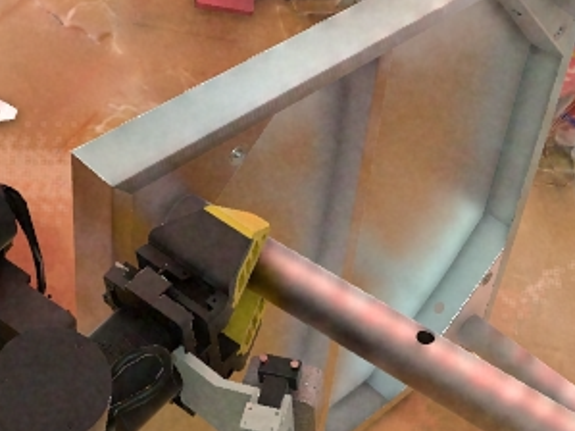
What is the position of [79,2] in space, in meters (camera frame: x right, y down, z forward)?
(-0.242, -0.247, 1.439)

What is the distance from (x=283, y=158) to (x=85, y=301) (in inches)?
6.96

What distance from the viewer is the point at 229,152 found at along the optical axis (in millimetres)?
759

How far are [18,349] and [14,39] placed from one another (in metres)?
0.864

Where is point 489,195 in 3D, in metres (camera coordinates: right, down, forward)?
(0.195, -0.020, 1.210)

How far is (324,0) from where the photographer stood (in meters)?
1.509

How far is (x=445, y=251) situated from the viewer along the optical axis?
120.0 centimetres

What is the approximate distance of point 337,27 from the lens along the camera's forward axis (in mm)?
818

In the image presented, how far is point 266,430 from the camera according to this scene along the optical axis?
0.626m

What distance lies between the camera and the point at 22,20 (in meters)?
1.401

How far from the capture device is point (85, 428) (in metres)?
0.566

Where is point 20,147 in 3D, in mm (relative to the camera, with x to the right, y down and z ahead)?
(-281, -72, 1300)

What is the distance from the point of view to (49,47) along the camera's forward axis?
4.556 ft

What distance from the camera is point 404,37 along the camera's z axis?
83.4cm
